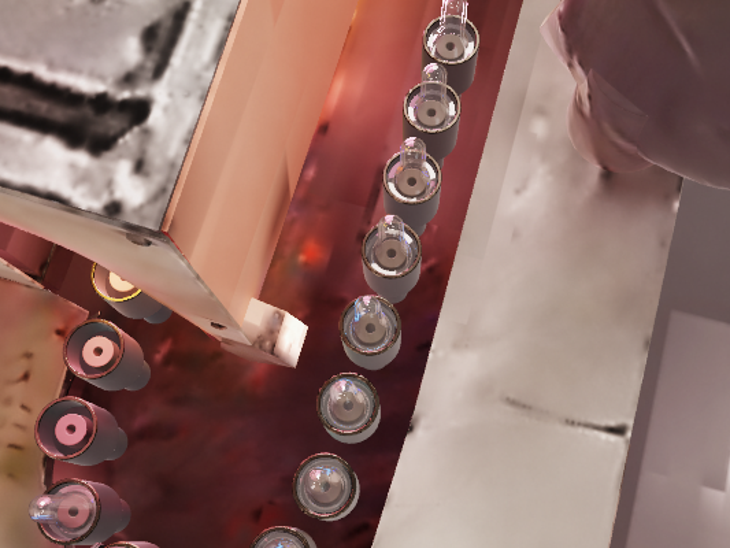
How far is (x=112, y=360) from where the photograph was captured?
57.0 centimetres

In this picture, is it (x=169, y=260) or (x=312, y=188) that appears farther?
(x=312, y=188)

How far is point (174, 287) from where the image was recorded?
42.1cm

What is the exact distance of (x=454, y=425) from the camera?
596mm

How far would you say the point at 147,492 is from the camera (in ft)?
2.052

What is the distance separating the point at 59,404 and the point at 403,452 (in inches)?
8.79

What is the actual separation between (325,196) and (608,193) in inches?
8.40

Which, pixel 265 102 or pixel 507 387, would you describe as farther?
pixel 507 387

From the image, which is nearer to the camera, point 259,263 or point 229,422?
point 259,263

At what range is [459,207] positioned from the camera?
0.679m

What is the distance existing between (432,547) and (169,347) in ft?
0.785

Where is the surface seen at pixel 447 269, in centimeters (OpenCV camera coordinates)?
(6.2, -0.4, 66.5)

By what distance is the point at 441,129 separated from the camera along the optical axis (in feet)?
1.906

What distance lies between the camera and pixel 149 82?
0.334 meters

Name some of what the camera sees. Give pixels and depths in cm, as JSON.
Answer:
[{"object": "holder cup", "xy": [408, 211], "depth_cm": 58.2}, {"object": "preform", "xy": [392, 237], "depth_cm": 52.1}]

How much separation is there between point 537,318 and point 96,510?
31.2 cm

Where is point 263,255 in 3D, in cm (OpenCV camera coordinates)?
(-6.5, -1.2, 56.6)

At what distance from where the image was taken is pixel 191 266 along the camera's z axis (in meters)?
0.365
